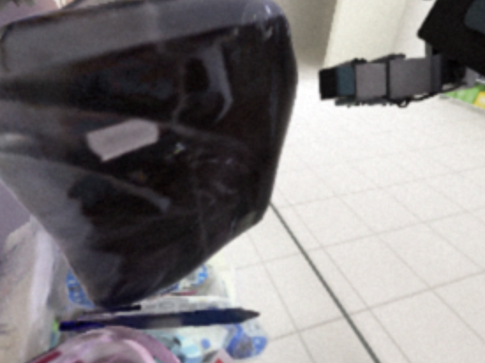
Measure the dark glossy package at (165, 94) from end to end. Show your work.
Physical span ≈ 14.4 cm
Opposite edges: (21, 204), (281, 7)
Apparent span = √((281 − 21)² + (204 − 7)²) = 326 px
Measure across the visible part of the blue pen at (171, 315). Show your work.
Physical span ≈ 12.8 cm
Opposite edges: (59, 321), (259, 311)
Apparent span = √((259 − 59)² + (321 − 311)²) = 200 px
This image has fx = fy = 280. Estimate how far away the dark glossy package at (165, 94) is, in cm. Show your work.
Depth = focal length × physical span / apparent span = 280 × 14.4 / 326 = 12.4 cm
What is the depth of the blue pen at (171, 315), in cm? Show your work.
Depth = focal length × physical span / apparent span = 280 × 12.8 / 200 = 17.9 cm
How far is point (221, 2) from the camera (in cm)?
9.7
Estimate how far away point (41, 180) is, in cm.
11.6
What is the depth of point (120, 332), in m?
0.17
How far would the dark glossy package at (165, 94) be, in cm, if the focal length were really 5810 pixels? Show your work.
Depth = focal length × physical span / apparent span = 5810 × 14.4 / 326 = 256.6 cm
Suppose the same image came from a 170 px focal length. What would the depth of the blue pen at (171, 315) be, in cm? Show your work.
Depth = focal length × physical span / apparent span = 170 × 12.8 / 200 = 10.9 cm
